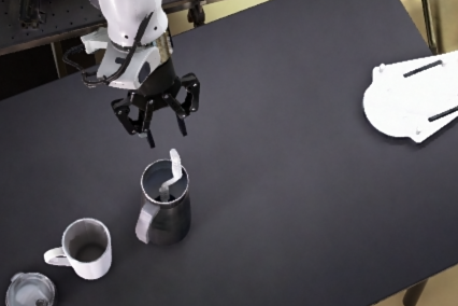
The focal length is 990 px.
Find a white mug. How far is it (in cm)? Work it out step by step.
Location: (85, 236)
Edge pixels: (74, 268), (94, 218)
Apparent span = sqrt((94 - 74)^2 + (268 - 218)^2) = 54 px
True span ≈ 9.5 cm
Distance = focal length * true span / apparent span = 990 * 9.5 / 54 = 174.2 cm
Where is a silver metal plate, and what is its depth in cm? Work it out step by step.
Location: (406, 113)
Edge pixels: (400, 62), (444, 127)
Apparent span = sqrt((444 - 400)^2 + (127 - 62)^2) = 78 px
True span ≈ 16.9 cm
Distance = focal length * true span / apparent span = 990 * 16.9 / 78 = 214.5 cm
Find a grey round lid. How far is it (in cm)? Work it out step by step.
Location: (33, 290)
Edge pixels: (6, 295), (56, 300)
Apparent span = sqrt((56 - 6)^2 + (300 - 295)^2) = 50 px
True span ≈ 9.4 cm
Distance = focal length * true span / apparent span = 990 * 9.4 / 50 = 186.1 cm
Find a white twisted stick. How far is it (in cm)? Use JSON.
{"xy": [173, 153], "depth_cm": 162.2}
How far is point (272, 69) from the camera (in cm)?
209.6
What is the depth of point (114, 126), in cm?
200.5
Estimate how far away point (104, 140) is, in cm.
198.9
